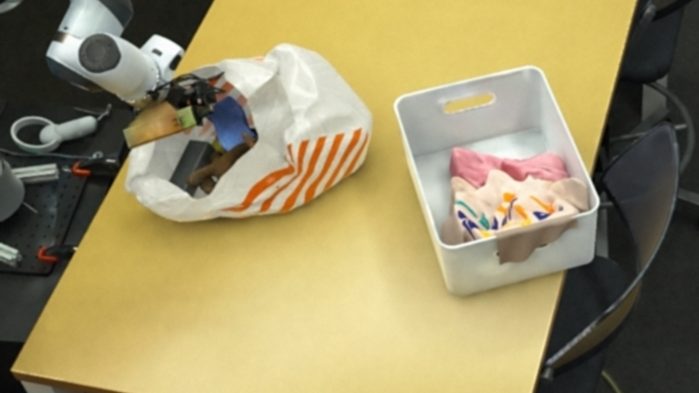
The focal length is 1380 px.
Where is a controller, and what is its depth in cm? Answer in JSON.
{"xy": [76, 126], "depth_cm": 291.2}
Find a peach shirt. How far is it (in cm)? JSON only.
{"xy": [533, 209], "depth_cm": 242.6}
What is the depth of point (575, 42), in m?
2.91
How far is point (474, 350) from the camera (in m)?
2.42
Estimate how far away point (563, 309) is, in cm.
281.2
